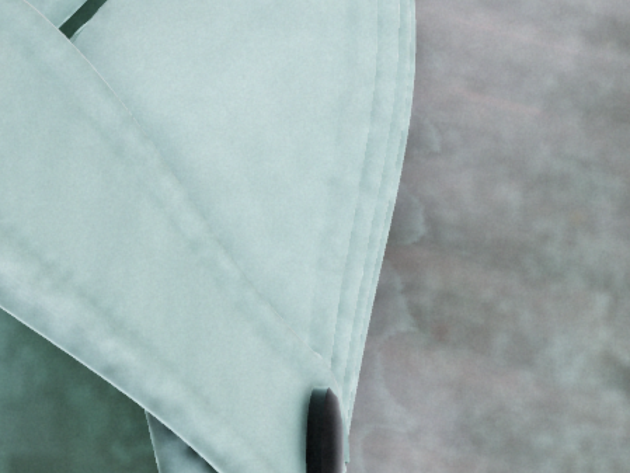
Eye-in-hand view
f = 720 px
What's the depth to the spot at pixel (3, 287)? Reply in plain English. I'd say 1.6in.
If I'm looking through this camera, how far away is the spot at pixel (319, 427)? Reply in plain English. The spot at pixel (319, 427) sits about 2.9in away.
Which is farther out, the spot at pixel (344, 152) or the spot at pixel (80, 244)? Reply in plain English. The spot at pixel (344, 152) is further away.
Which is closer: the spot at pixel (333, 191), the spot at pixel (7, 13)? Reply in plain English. That would be the spot at pixel (7, 13).
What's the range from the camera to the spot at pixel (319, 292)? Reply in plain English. The depth is 3.5in.
